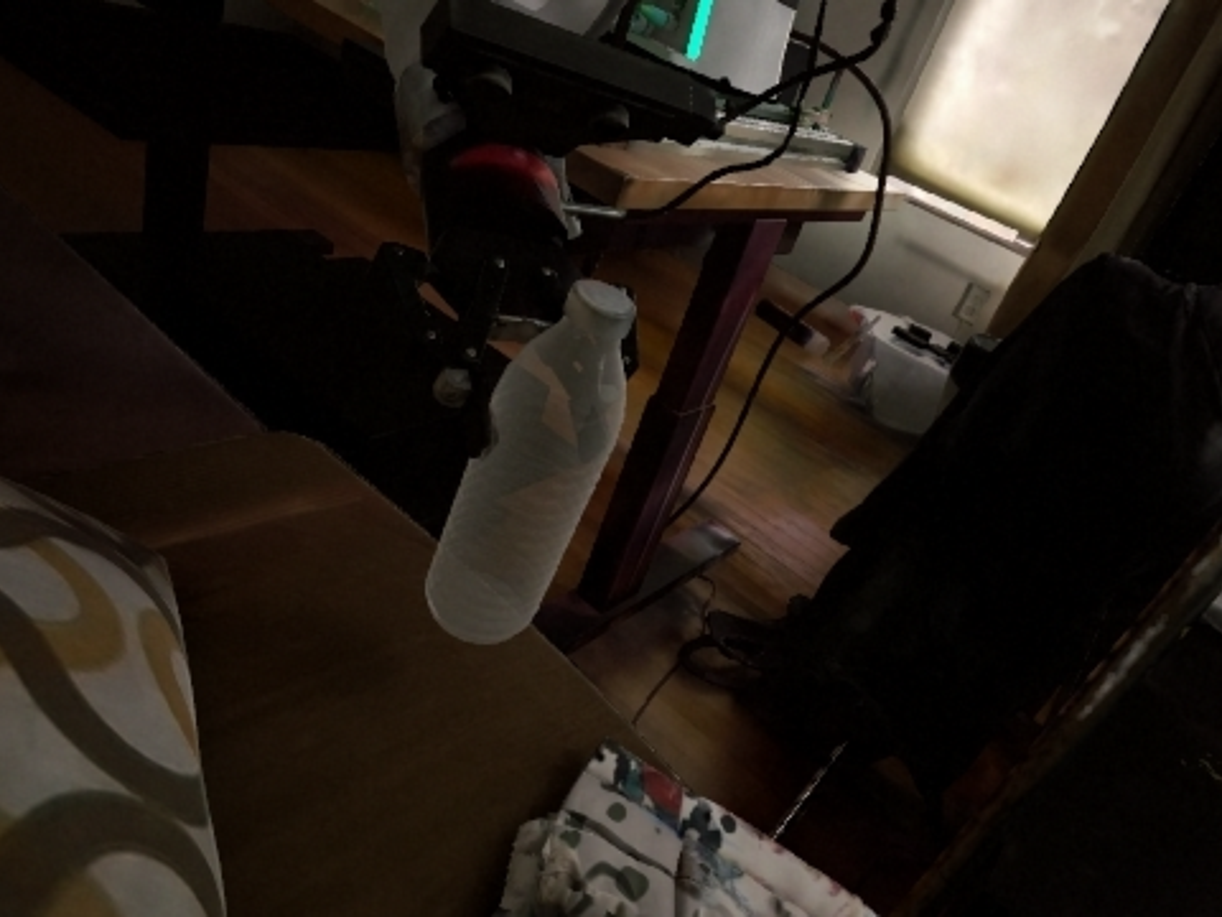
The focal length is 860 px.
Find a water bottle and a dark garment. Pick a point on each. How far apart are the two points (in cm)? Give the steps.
Water bottle: pixel (540, 419), depth ≈ 36.7 cm
Dark garment: pixel (1095, 398), depth ≈ 107.2 cm
Difference in the image plane ≈ 57.0 cm
Depth difference = 107.2 − 36.7 = 70.5 cm
Distance = √(difference in the image plane² + depth difference²) = √(57.0² + 70.5²) = 90.7 cm
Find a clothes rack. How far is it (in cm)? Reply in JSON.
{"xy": [1111, 681], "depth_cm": 53.2}
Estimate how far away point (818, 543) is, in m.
1.754
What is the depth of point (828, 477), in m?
2.028
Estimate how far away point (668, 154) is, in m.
0.772
